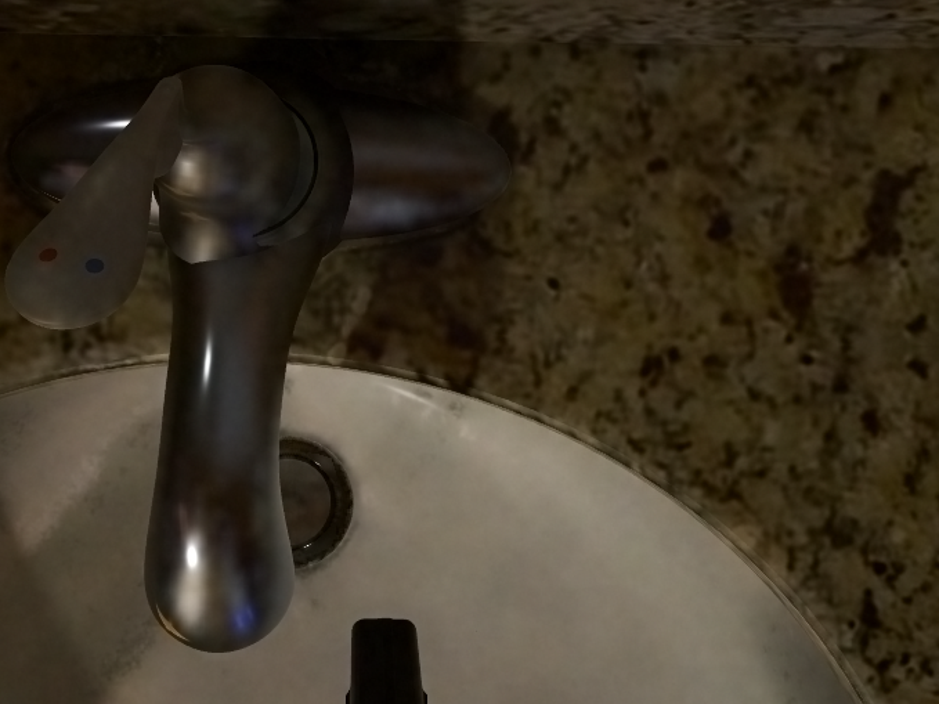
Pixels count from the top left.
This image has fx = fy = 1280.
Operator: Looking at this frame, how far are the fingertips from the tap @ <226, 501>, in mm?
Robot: approx. 124mm
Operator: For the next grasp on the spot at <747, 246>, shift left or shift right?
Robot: right
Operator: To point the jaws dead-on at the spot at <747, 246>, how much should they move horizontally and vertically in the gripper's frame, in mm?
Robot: right 121mm, up 42mm
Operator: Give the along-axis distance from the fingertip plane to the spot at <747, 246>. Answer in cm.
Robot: approx. 21.5cm
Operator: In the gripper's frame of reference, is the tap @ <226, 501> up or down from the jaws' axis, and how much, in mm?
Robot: down 10mm
